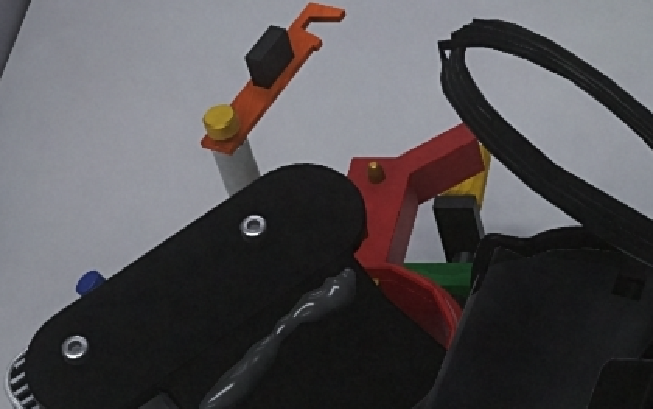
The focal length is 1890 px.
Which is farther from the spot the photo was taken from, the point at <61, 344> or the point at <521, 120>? point at <521, 120>
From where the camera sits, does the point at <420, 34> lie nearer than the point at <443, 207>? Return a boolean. False
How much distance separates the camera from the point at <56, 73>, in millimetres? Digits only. 947
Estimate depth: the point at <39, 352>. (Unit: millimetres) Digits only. 379
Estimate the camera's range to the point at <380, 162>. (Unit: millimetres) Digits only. 639
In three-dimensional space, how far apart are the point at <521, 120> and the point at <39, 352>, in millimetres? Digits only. 497
